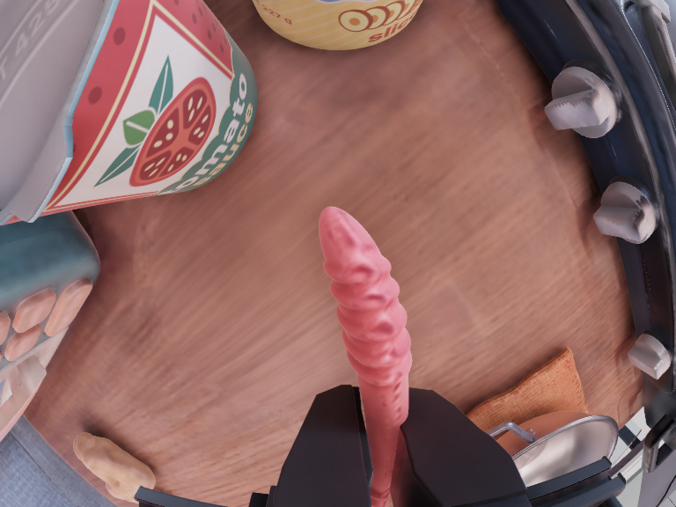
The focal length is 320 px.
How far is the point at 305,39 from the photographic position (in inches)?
3.53

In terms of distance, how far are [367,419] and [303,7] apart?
0.343 ft

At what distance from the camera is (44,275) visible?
67mm

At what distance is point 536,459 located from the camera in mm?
136

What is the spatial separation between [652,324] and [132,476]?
29.9cm

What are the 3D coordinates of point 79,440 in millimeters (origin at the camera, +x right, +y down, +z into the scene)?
(-151, 109, 120)

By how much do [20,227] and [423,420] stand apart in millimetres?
118

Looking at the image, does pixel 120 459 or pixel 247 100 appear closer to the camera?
pixel 247 100

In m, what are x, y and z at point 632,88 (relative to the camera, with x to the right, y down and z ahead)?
(0.097, -0.054, 0.063)

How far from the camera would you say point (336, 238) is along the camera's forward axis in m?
0.05

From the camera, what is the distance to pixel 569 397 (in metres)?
0.13

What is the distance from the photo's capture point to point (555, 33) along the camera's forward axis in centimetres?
7.4

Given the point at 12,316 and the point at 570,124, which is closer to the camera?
the point at 12,316

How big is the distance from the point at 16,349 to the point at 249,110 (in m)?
0.12

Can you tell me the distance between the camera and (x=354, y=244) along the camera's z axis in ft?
0.17

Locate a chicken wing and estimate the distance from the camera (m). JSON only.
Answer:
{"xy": [126, 482], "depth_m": 0.125}

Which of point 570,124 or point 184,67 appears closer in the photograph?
point 184,67

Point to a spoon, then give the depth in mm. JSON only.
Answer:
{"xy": [349, 247], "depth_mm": 53}

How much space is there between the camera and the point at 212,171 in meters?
0.10
